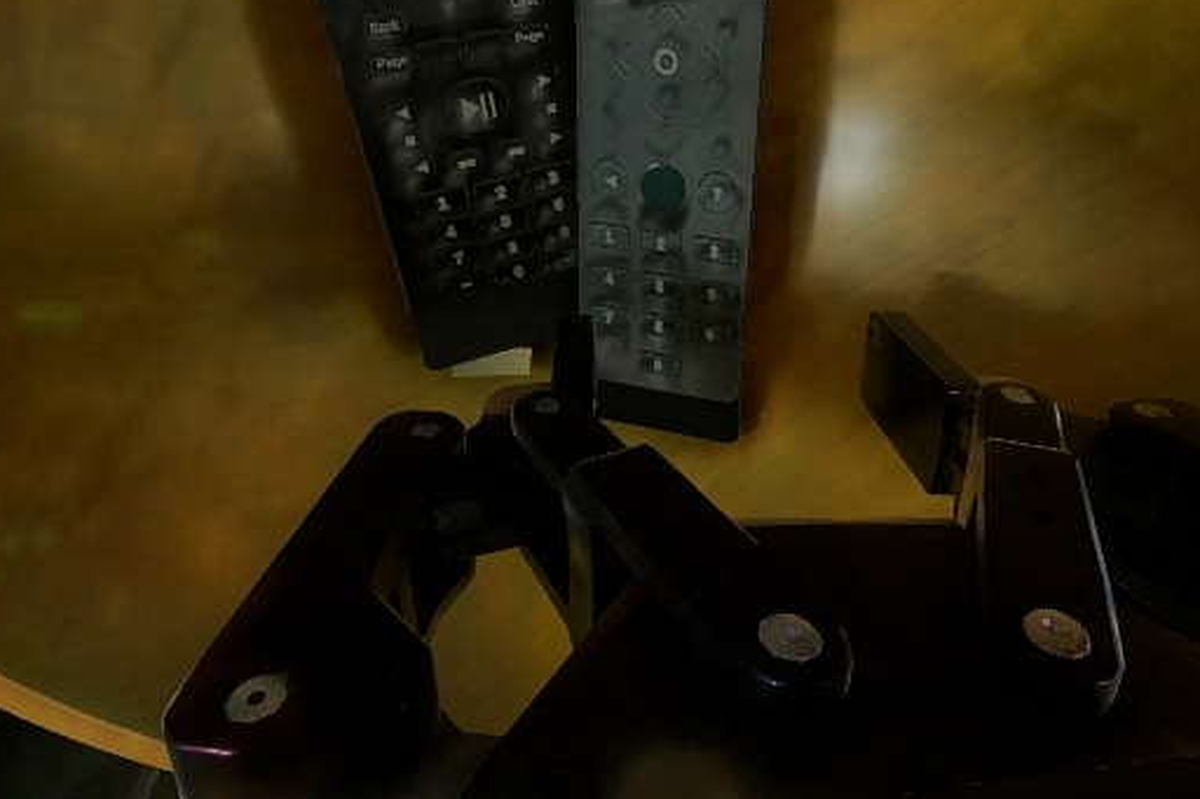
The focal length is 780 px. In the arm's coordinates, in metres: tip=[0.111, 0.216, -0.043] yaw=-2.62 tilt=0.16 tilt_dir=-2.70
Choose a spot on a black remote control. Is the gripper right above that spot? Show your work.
Black remote control: pixel (652, 249)
Spot straight below the gripper: (683, 290)
Error right in the image ≈ -0.007 m
Error up in the image ≈ 0.011 m
Image right, in the arm's axes = (cos(yaw), sin(yaw)) = (cos(-2.62), sin(-2.62)) = (-0.867, -0.498)
Image up, in the arm's axes = (-sin(yaw), cos(yaw)) = (0.498, -0.867)
Move = error right × image right + error up × image up = -0.007 × (-0.867, -0.498) + 0.011 × (0.498, -0.867) = (0.012, -0.006) m
New position = tip + move = (0.111, 0.216) + (0.012, -0.006) = (0.123, 0.210) m
Length of the move = √(0.012² + (-0.006)²) = 0.013 m
Lined up (within 0.02 m)? 0.013 < 0.02, so yes
